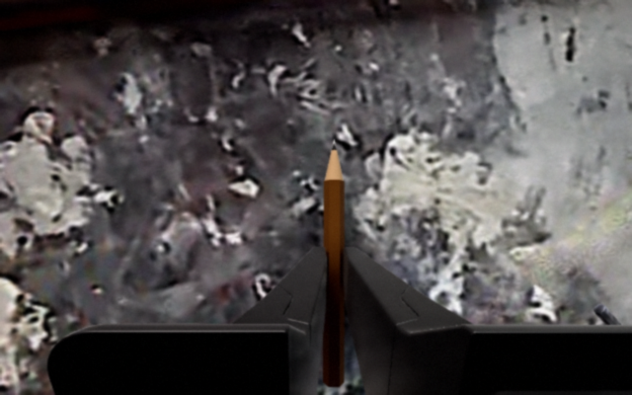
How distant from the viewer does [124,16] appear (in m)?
0.127

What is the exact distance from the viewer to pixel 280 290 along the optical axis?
7.3cm

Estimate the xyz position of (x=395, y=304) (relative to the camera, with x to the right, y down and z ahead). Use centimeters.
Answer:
(1.7, 2.3, 6.7)

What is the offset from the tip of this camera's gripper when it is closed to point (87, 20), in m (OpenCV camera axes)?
(-0.098, -0.094, 0.015)

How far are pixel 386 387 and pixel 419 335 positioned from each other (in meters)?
0.024

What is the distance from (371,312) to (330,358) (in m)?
0.043

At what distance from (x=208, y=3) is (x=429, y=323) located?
0.138 meters

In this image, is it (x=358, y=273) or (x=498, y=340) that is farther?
(x=358, y=273)

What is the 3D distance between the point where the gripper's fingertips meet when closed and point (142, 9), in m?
0.123

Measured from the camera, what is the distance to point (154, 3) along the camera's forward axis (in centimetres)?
12.2

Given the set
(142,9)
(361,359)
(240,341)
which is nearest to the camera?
(240,341)

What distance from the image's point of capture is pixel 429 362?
47 millimetres

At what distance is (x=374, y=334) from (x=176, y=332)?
4.9 centimetres

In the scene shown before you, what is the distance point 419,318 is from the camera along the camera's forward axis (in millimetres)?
61

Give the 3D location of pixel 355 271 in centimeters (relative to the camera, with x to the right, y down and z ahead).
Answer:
(1.1, 2.0, 8.7)

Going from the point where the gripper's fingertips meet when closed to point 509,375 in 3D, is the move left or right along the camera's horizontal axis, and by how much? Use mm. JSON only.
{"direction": "right", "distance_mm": 18}

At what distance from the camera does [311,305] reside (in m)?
0.066

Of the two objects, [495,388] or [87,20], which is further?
[87,20]

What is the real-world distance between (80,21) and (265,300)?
0.139m

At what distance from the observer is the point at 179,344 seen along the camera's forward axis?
3.6cm

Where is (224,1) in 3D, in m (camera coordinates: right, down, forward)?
(-0.037, -0.079, 0.126)

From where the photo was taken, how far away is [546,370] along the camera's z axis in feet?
0.125

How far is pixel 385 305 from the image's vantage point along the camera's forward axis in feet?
0.218

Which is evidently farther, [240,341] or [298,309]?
[298,309]

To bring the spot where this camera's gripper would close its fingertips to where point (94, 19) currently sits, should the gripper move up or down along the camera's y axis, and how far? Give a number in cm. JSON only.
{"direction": "up", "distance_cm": 9.5}

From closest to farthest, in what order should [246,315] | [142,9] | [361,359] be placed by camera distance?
1. [246,315]
2. [361,359]
3. [142,9]

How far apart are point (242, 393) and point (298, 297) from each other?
0.103 ft
